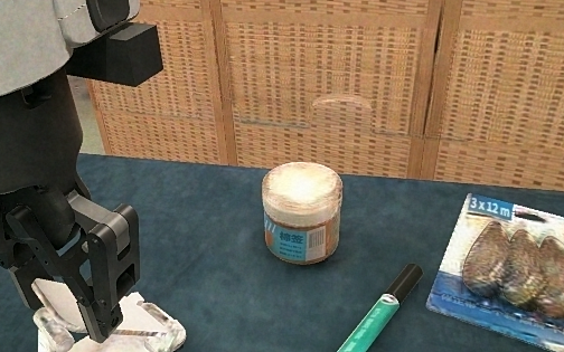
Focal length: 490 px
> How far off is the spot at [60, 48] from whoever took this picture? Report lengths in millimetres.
202 mm
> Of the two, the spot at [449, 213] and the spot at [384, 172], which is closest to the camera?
The spot at [449, 213]
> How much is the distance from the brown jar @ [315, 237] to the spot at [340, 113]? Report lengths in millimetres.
700 mm
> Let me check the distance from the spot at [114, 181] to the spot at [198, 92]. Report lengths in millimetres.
706 mm
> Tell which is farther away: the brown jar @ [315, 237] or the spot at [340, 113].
The spot at [340, 113]
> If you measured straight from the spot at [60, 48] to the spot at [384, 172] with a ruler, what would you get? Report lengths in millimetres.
999 mm
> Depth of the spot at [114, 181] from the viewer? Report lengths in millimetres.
589 mm
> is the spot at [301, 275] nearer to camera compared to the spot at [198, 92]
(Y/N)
Y
